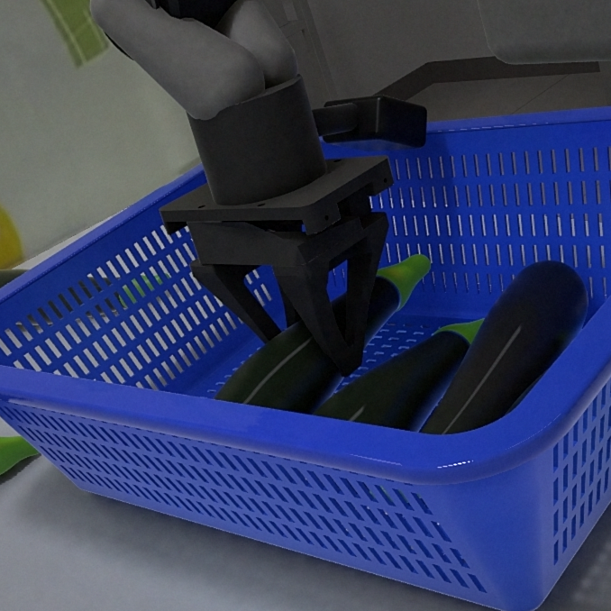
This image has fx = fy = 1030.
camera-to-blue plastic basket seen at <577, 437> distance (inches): 13.9
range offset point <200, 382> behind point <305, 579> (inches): 7.1
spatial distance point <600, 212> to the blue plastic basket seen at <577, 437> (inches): 7.8
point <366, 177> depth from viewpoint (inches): 18.5
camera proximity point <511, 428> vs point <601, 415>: point <511, 428>
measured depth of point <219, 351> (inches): 25.0
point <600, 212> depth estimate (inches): 20.4
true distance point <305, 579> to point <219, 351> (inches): 8.7
